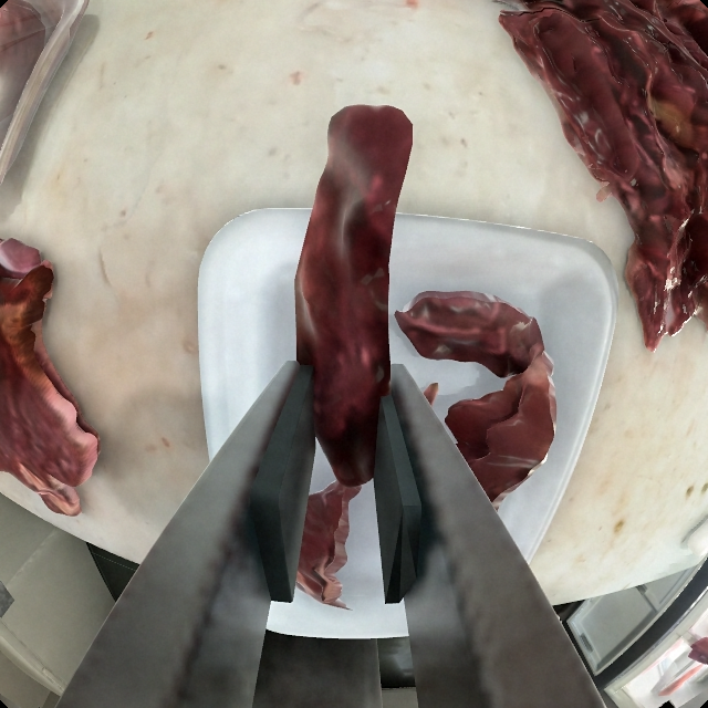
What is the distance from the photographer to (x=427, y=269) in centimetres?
10.7

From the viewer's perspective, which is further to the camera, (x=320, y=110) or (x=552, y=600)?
(x=552, y=600)

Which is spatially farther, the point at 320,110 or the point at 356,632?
the point at 356,632

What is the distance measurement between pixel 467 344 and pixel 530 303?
0.109 ft

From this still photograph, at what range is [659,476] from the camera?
5.71 inches

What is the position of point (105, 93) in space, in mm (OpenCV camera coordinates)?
(-112, -118, 92)

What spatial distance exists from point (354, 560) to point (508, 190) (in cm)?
18.0

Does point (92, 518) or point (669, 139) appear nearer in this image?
point (669, 139)

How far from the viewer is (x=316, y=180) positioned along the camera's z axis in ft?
0.359

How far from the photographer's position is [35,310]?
107 millimetres

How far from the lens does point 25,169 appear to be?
98mm

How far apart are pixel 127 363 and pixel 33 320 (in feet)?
0.187

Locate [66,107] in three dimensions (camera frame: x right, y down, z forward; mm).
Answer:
(-139, -119, 92)

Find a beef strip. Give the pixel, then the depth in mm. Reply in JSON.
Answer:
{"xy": [372, 173], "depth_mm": 43}

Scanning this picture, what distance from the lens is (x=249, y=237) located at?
0.094 m

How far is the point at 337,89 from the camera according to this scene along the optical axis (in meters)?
0.099

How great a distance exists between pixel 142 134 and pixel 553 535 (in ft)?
0.935

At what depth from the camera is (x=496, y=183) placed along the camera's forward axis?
0.357 ft
